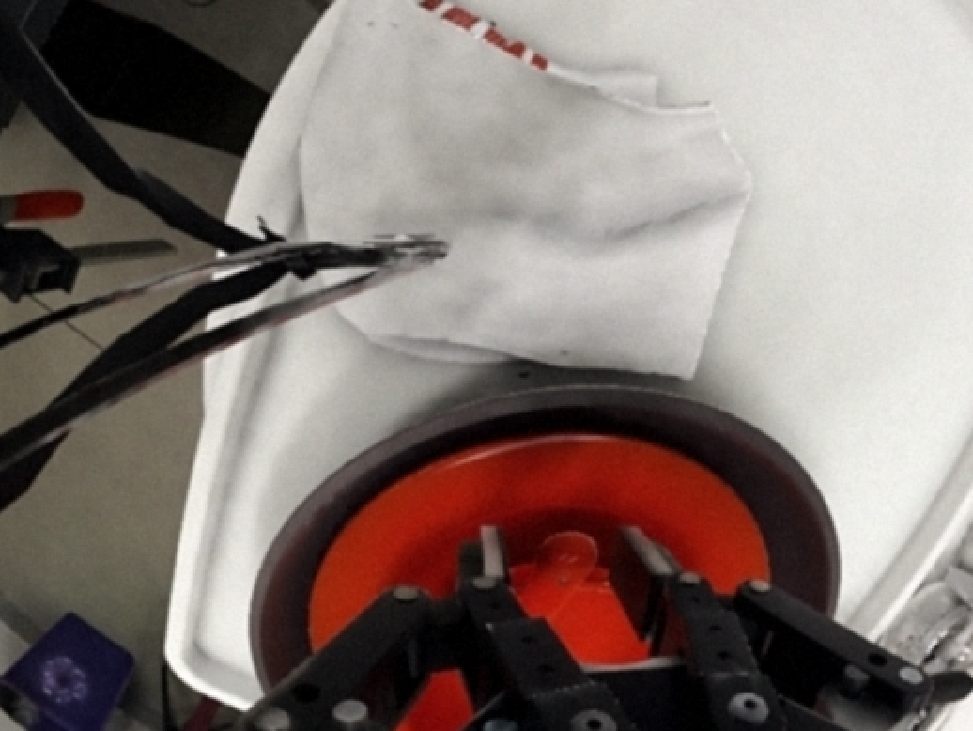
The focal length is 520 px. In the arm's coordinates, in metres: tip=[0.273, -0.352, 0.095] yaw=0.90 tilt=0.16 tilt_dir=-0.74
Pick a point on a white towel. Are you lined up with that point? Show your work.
White towel: at (541, 232)
Going straight down, the gripper lands at: (535, 472)
Offset right in the picture ≈ -0.003 m
Offset up in the picture ≈ 0.101 m
Picture right, in the arm's axes = (cos(yaw), sin(yaw)) = (cos(0.90), sin(0.90)) = (0.622, 0.783)
Picture up, in the arm's axes = (-sin(yaw), cos(yaw)) = (-0.783, 0.622)
Move = offset right * picture right + offset up * picture up = -0.003 * (0.622, 0.783) + 0.101 * (-0.783, 0.622) = (-0.081, 0.060) m
New position = tip + move = (0.273, -0.352) + (-0.081, 0.060) = (0.192, -0.292) m
Length of the move = sqrt((-0.081)^2 + 0.060^2) = 0.101 m
Lined up (within 0.02 m)? 0.101 >= 0.02, so no
